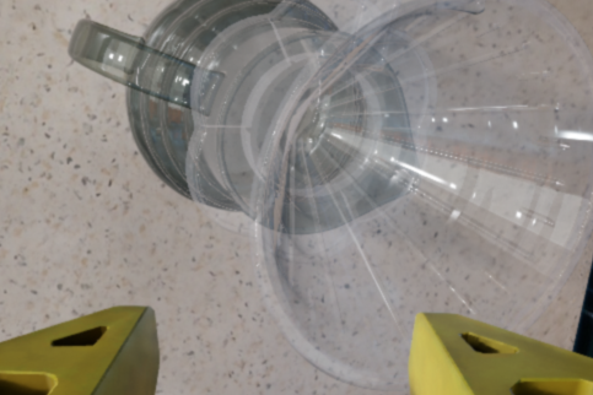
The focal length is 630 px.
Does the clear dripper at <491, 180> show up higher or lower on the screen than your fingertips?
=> higher
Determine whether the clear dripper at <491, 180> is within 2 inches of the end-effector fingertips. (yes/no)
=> no
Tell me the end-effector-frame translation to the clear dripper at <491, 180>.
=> right: 2.5 inches; down: 1.2 inches; forward: 3.7 inches
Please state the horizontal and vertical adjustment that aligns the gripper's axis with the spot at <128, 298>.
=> left: 3.1 inches; down: 5.8 inches
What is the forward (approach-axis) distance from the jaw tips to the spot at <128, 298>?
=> 6.7 inches
